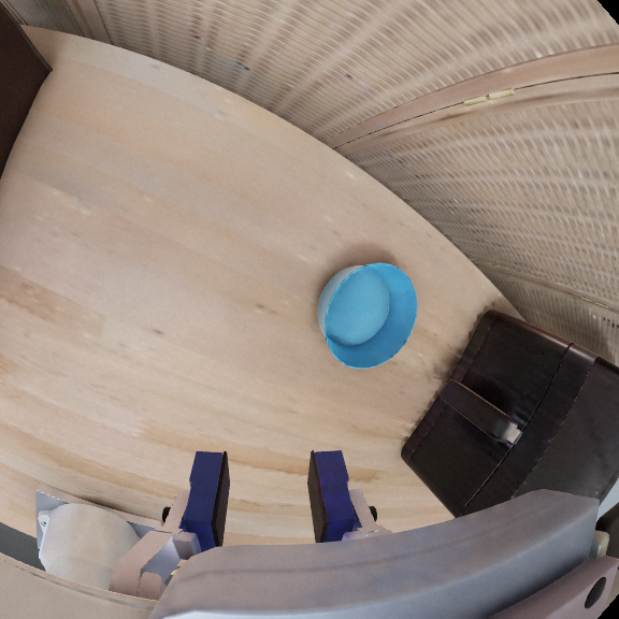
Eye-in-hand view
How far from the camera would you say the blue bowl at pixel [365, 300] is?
0.355 metres

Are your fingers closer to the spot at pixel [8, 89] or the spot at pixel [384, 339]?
the spot at pixel [384, 339]

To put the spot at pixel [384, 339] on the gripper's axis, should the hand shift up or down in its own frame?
down

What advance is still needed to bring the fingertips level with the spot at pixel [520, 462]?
0.114 metres

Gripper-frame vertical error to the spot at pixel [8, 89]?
0.235 metres up

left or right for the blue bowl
right

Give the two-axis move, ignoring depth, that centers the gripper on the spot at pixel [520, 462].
0.318 metres to the right, then 0.167 metres down

